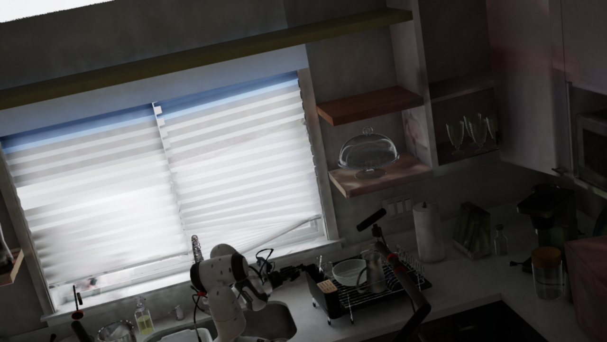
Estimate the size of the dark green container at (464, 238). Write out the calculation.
Actual span ≈ 30.6 cm
Edges: (470, 201), (472, 259)
Span in the image = √((472 − 470)² + (259 − 201)²) = 58 px
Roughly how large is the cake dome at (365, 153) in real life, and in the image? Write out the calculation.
Actual span ≈ 23.3 cm
Edges: (348, 166), (387, 137)
Span in the image = √((387 − 348)² + (166 − 137)²) = 49 px
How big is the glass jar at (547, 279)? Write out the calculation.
Actual span ≈ 22.7 cm
Edges: (545, 246), (549, 300)
Span in the image = √((549 − 545)² + (300 − 246)²) = 54 px
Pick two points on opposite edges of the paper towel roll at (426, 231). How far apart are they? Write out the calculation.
Actual span ≈ 12.7 cm
Edges: (416, 233), (441, 230)
Span in the image = √((441 − 416)² + (233 − 230)²) = 25 px
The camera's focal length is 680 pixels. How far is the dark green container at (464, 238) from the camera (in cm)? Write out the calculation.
Depth = focal length × actual span ÷ span in the image = 680 × 30.6 ÷ 58 = 358.8 cm
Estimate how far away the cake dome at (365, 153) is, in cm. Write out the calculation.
Depth = focal length × actual span ÷ span in the image = 680 × 23.3 ÷ 49 = 323.3 cm
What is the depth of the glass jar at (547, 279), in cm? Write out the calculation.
Depth = focal length × actual span ÷ span in the image = 680 × 22.7 ÷ 54 = 285.9 cm
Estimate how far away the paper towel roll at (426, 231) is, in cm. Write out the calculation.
Depth = focal length × actual span ÷ span in the image = 680 × 12.7 ÷ 25 = 345.4 cm
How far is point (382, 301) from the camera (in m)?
3.03
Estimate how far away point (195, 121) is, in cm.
319.9
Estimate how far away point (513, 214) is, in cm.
367.1
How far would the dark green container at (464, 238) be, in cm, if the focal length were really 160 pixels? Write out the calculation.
Depth = focal length × actual span ÷ span in the image = 160 × 30.6 ÷ 58 = 84.4 cm
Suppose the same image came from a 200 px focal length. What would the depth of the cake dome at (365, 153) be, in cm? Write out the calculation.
Depth = focal length × actual span ÷ span in the image = 200 × 23.3 ÷ 49 = 95.1 cm
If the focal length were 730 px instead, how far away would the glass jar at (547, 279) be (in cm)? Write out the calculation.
Depth = focal length × actual span ÷ span in the image = 730 × 22.7 ÷ 54 = 306.9 cm
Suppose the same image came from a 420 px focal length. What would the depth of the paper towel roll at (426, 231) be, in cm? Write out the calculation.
Depth = focal length × actual span ÷ span in the image = 420 × 12.7 ÷ 25 = 213.4 cm
